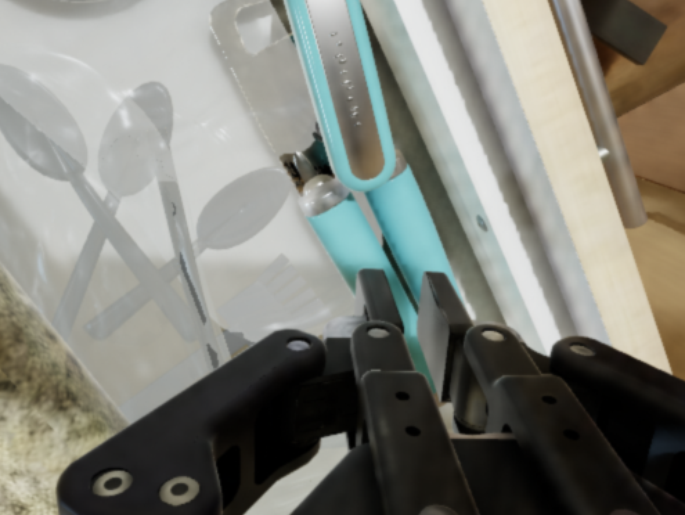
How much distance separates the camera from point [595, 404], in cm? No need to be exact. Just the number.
12
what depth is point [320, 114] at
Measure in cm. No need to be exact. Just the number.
21
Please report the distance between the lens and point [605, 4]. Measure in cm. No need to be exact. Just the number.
90
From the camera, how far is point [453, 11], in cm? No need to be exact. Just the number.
19
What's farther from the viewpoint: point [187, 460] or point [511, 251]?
point [511, 251]
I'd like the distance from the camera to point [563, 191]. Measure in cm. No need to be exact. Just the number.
19
